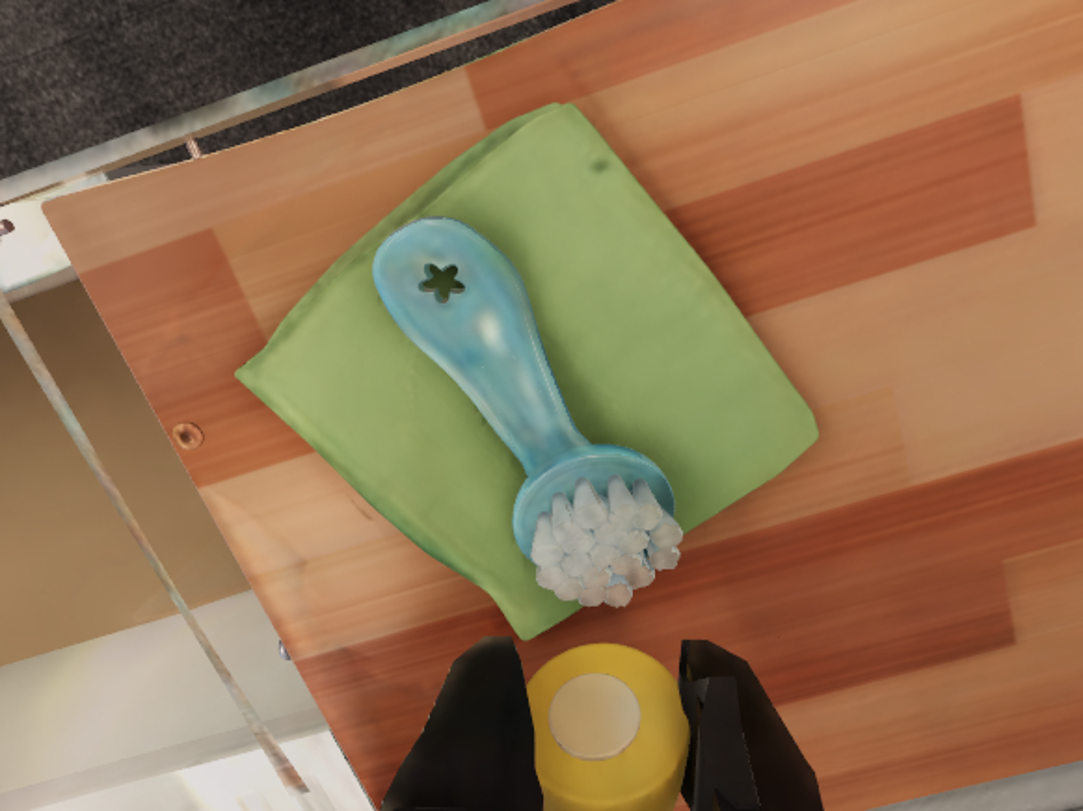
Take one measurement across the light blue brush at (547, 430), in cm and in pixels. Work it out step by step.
Physical span ≈ 9.6 cm
Opposite edges: (428, 215), (635, 589)
Span in pixels = sqrt((635 - 428)^2 + (589 - 215)^2) = 427 px
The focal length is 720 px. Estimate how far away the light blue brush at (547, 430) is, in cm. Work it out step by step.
Depth = focal length * physical span / span in pixels = 720 * 9.6 / 427 = 16.2 cm
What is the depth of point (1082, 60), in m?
0.156
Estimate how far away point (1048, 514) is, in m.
0.192
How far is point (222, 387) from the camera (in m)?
0.180
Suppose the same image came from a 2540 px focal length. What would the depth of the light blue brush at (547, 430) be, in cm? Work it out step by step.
Depth = focal length * physical span / span in pixels = 2540 * 9.6 / 427 = 57.1 cm
